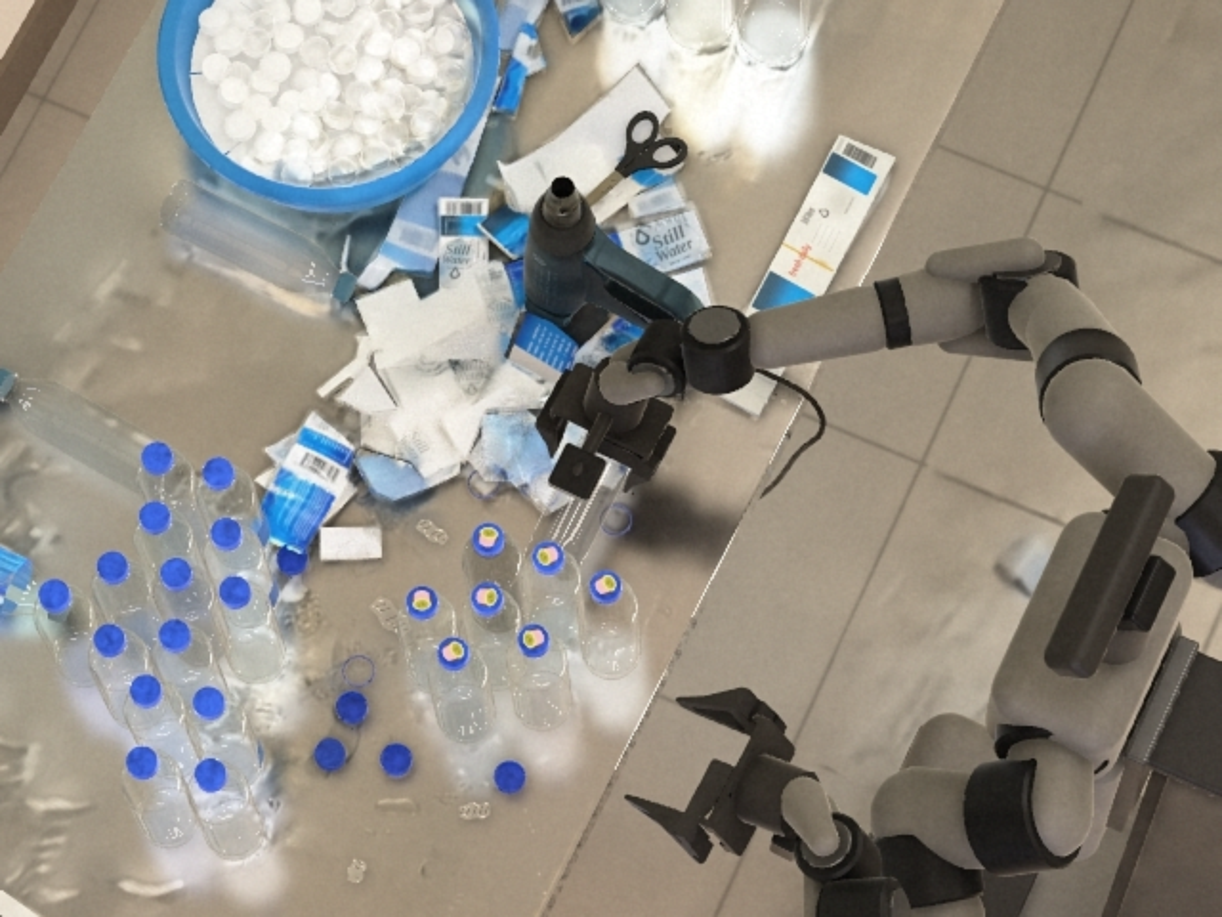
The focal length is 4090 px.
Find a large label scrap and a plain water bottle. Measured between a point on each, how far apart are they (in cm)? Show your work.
Large label scrap: pixel (587, 159), depth ≈ 403.0 cm
Plain water bottle: pixel (247, 631), depth ≈ 370.8 cm
Difference across the image ≈ 54.5 cm
Depth difference = 403.0 - 370.8 = 32.2 cm
Distance = √(difference across the image² + depth difference²) = √(54.5² + 32.2²) = 63.3 cm
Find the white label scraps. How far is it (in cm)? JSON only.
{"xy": [419, 325], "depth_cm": 396.6}
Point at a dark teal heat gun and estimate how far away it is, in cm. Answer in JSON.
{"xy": [554, 232], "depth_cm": 377.9}
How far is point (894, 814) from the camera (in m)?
3.403
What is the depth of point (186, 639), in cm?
365.8
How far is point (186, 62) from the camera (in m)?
4.019
